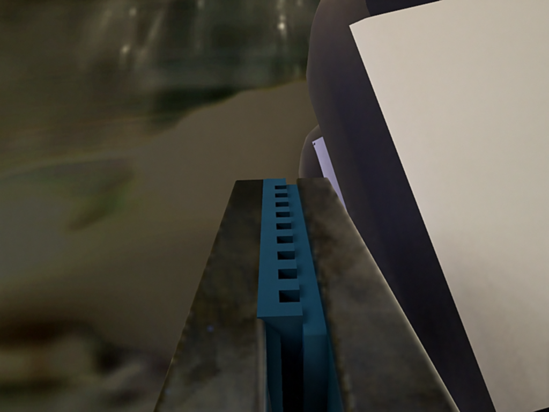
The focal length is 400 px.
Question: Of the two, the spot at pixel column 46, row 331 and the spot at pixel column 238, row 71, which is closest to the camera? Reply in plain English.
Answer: Looking at the spot at pixel column 46, row 331 and the spot at pixel column 238, row 71, the camera sits closer to the spot at pixel column 46, row 331.

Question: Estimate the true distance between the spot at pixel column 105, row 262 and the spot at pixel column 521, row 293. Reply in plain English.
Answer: The real-world distance between the spot at pixel column 105, row 262 and the spot at pixel column 521, row 293 is approximately 18.3 centimeters.

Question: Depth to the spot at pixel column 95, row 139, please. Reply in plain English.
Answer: From the viewpoint of this photo, the spot at pixel column 95, row 139 is 22.4 centimeters away.

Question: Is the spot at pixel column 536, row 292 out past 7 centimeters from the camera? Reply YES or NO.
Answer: YES

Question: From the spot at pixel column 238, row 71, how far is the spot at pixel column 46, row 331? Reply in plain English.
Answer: The real-world distance between the spot at pixel column 238, row 71 and the spot at pixel column 46, row 331 is approximately 17.2 centimeters.

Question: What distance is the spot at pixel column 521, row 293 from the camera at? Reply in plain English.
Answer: Measured from the camera, the spot at pixel column 521, row 293 is 9.1 centimeters away.

